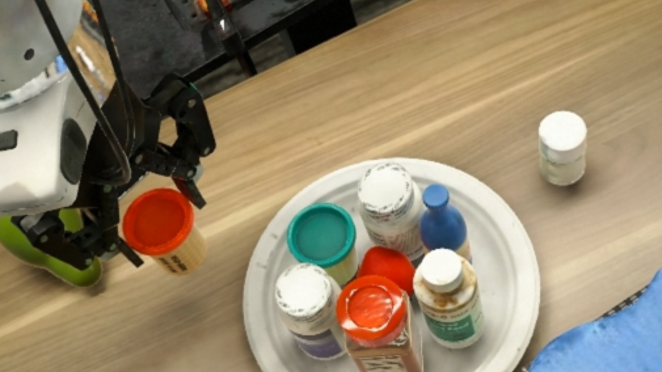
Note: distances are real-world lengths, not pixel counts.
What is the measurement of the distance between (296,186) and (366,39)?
151 mm

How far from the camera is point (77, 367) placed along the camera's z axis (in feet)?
2.41

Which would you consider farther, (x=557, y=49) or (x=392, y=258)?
(x=557, y=49)

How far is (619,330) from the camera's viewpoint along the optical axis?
0.58 m

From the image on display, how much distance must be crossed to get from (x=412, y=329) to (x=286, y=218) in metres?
0.16

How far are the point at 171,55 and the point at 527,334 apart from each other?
58.2cm

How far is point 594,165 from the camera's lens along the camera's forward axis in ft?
2.39

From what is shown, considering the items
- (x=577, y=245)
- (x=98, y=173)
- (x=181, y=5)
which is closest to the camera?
(x=98, y=173)

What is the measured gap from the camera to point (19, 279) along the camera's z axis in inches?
30.88

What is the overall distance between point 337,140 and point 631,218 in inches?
9.40

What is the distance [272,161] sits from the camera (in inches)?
31.07

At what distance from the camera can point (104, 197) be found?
0.57 meters

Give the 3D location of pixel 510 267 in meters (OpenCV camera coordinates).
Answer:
(0.129, 0.059, 0.684)

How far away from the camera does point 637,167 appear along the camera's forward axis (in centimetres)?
72.0

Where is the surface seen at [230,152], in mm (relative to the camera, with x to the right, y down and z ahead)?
(-86, -28, 802)

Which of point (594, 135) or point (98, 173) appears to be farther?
point (594, 135)

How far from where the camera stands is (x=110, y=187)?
57.0cm
